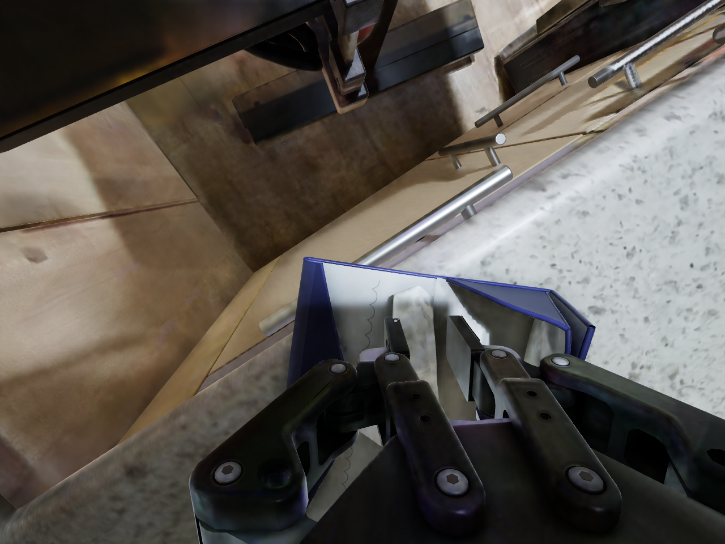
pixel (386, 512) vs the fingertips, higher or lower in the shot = lower
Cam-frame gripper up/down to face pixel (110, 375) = down
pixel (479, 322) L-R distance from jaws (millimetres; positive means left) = -32
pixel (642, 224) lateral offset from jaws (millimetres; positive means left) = -114
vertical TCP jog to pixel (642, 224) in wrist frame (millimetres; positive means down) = -48
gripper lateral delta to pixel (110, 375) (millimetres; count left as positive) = +273
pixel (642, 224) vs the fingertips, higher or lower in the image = higher
